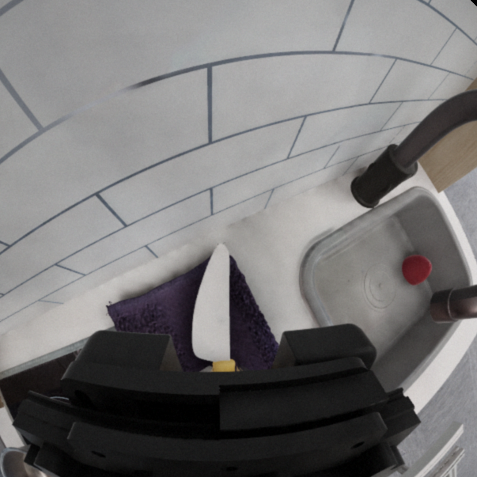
> Quick one: is the dark red toy leftward of the tool tip? Yes or no?
no
> As viewed from the wrist camera, by how much is the dark red toy above or below the gripper's line? Round it.
Offset is 2 centimeters up.
